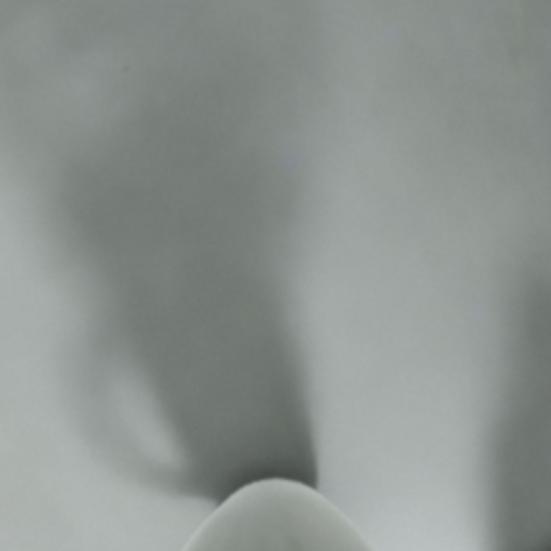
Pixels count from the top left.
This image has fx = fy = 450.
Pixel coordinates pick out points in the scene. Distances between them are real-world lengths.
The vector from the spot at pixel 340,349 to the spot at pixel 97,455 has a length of 4.2 inches.
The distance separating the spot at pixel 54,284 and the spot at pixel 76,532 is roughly 4.3 inches.
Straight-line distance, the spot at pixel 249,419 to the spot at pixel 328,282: 2.4 inches.
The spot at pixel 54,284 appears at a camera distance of 6.6 inches.
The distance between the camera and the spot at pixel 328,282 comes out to 6.6 inches.
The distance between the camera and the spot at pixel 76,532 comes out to 6.3 inches.
